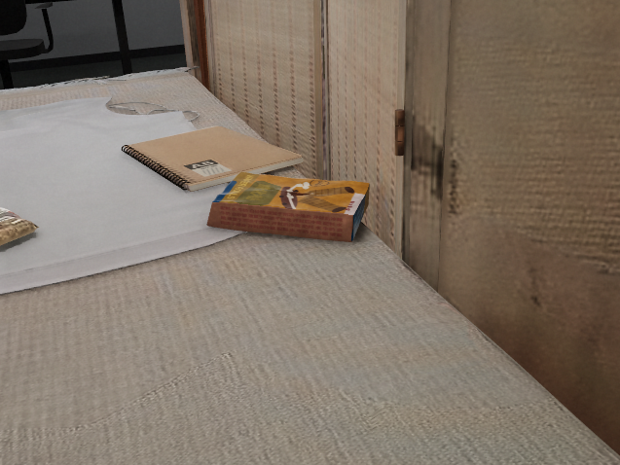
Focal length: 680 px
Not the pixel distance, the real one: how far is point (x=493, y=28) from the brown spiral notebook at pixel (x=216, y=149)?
roughly 455 mm
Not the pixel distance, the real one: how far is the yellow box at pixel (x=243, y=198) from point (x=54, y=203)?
roughly 237 mm
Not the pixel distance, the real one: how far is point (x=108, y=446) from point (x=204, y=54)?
roughly 1182 mm
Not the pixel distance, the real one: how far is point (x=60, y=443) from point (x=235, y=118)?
roughly 738 mm
